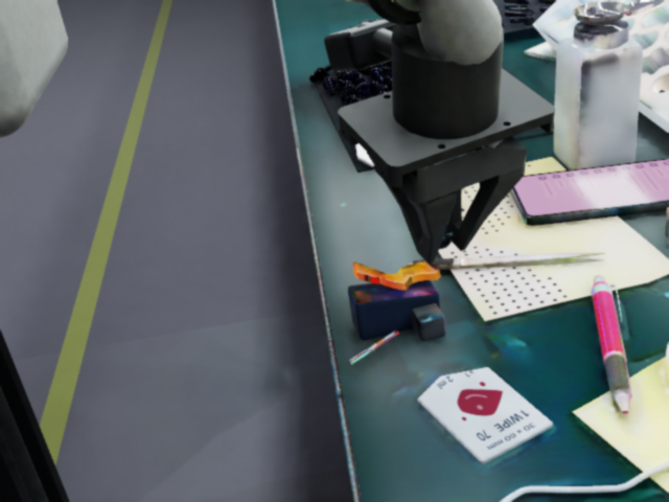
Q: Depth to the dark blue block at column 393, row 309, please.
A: 574 mm
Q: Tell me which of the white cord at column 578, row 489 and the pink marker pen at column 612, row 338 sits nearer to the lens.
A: the white cord
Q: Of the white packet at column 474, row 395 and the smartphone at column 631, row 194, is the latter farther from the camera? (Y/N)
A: Y
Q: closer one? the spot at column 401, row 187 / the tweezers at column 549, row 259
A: the spot at column 401, row 187
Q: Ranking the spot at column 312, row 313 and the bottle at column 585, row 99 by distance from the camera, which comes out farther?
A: the spot at column 312, row 313
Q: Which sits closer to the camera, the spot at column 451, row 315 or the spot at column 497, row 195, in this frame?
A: the spot at column 497, row 195
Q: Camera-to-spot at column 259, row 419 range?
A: 1659 mm
